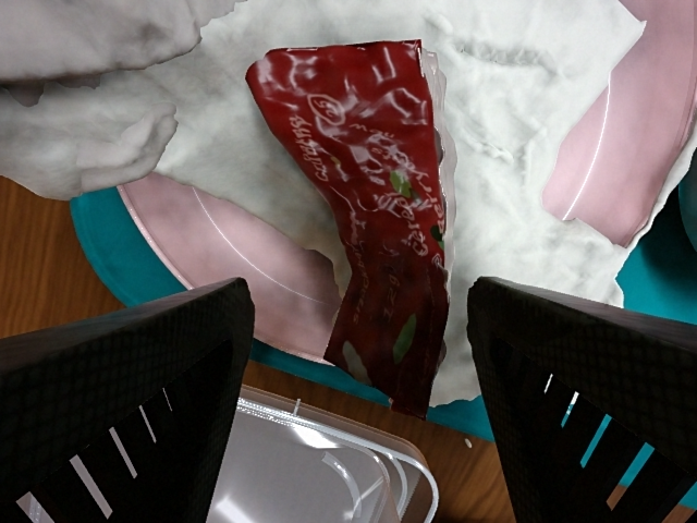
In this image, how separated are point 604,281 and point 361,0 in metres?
0.10

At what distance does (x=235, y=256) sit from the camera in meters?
0.13

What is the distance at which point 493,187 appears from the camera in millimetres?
100

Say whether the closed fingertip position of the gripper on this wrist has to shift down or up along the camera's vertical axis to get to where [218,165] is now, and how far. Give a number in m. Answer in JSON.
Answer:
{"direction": "up", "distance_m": 0.034}

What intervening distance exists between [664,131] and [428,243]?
96 mm

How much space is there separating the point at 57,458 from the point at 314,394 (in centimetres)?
13.5

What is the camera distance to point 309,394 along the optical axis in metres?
0.15

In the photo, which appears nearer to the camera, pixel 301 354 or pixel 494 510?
pixel 301 354

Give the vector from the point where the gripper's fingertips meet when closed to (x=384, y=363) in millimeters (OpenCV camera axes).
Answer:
(6, 11, -10)

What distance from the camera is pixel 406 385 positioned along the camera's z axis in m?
0.07

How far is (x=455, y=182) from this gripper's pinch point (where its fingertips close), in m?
0.05

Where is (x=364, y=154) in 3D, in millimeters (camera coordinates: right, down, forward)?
(4, -24, 75)

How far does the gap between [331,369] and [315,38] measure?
110 millimetres

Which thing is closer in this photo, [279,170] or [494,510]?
[279,170]

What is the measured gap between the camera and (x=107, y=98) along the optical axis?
0.06 m

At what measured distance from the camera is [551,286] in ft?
0.34

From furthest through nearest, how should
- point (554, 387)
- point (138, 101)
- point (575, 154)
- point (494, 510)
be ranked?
point (494, 510) > point (575, 154) > point (138, 101) > point (554, 387)

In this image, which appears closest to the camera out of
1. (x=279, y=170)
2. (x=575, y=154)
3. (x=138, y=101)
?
(x=138, y=101)

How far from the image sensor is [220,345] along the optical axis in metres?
0.06

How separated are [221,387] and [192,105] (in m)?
0.06

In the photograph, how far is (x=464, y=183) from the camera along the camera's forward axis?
10.1 centimetres

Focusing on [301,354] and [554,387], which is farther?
[301,354]

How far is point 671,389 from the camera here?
0.03 metres

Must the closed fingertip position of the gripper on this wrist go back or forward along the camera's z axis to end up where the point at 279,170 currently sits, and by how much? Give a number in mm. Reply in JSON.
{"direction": "forward", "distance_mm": 22}

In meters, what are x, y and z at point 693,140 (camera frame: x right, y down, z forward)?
(0.102, -0.036, 0.097)

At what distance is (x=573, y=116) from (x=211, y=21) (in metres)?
0.10

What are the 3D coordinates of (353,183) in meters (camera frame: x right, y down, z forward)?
(0.001, -0.018, 0.076)
